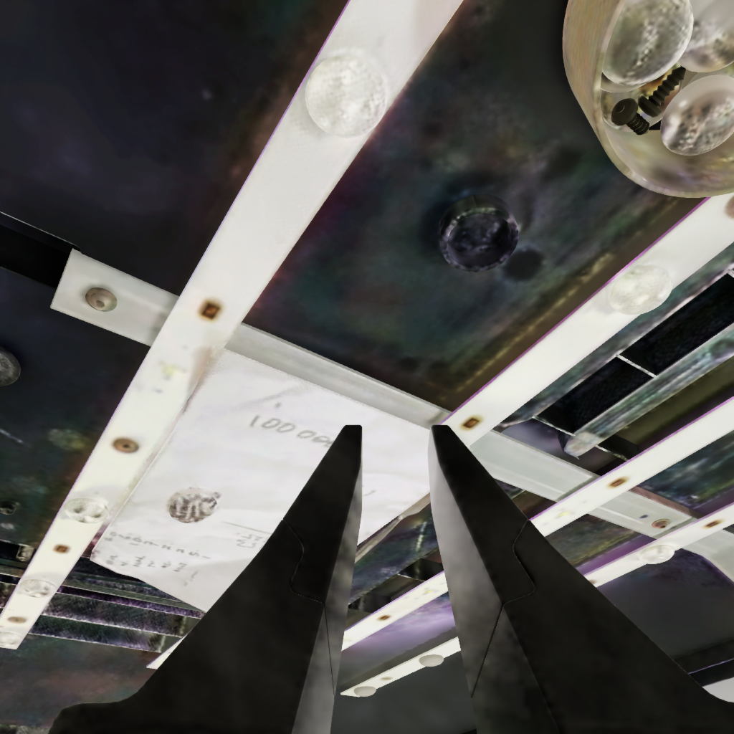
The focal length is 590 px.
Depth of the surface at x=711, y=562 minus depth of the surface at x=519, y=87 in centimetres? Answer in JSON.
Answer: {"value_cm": 16.6}
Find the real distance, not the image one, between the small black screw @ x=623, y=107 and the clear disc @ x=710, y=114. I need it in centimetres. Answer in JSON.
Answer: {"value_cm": 1.7}
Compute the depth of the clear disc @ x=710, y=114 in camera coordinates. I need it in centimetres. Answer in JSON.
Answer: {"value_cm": 11.3}
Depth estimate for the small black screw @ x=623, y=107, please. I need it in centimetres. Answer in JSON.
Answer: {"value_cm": 11.3}
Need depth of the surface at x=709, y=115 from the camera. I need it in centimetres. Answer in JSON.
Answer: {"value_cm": 11.3}
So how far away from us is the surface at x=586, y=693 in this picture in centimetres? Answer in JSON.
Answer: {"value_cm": 6.9}
